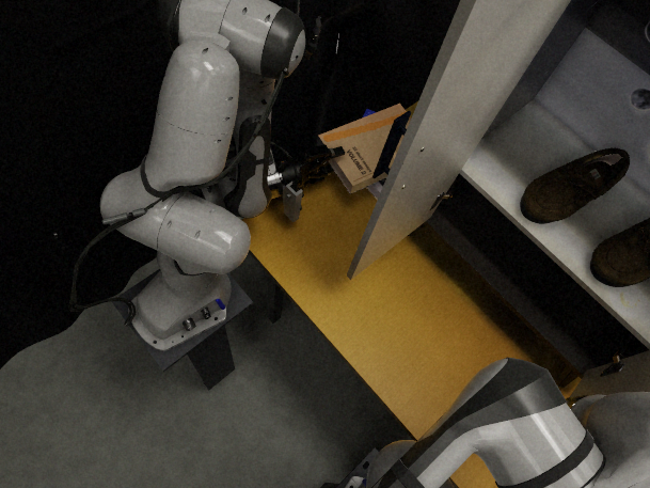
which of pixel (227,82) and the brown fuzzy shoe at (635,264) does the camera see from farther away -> the brown fuzzy shoe at (635,264)
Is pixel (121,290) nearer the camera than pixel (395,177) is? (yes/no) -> no
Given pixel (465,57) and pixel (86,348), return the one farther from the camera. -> pixel (86,348)
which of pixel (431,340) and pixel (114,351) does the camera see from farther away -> pixel (114,351)
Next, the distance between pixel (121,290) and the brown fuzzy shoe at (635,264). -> approx. 167.1 cm
